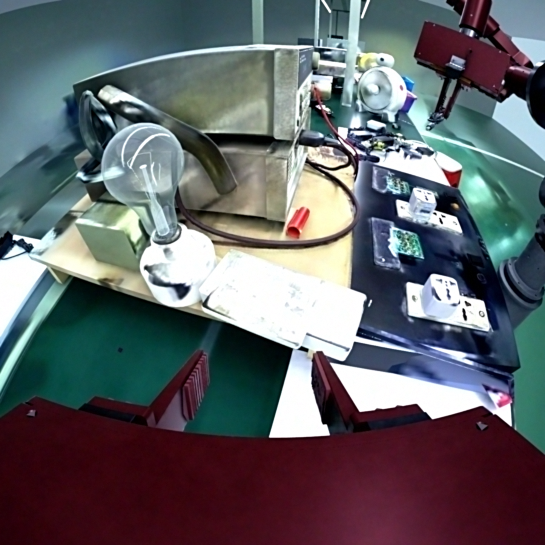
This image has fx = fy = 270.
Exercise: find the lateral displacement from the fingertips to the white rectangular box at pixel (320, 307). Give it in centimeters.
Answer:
Close to 5.1cm right.
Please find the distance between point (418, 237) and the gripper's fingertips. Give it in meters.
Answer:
0.330m.
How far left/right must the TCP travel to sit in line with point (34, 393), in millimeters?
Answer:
That's 343mm left.
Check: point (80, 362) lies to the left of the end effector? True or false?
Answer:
True.
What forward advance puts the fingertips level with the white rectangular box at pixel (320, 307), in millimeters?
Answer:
Roughly 89mm.
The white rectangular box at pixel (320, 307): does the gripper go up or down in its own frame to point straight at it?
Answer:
You'd move up.
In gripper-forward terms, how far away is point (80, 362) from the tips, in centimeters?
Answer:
14.1cm.
